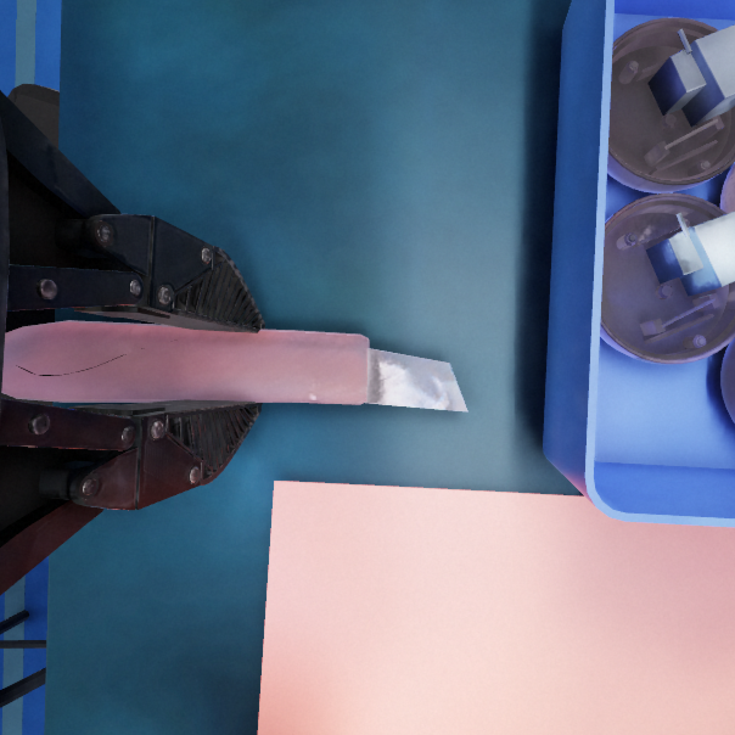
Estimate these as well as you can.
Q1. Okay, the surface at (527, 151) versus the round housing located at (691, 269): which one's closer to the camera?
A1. round housing located at (691, 269)

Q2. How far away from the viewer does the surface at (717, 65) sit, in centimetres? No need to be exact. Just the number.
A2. 16

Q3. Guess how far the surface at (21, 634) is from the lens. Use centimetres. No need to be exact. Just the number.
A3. 105

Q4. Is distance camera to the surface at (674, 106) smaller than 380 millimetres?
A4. Yes

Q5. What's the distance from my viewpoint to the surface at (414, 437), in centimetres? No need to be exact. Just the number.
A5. 20

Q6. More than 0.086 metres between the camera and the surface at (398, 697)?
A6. Yes

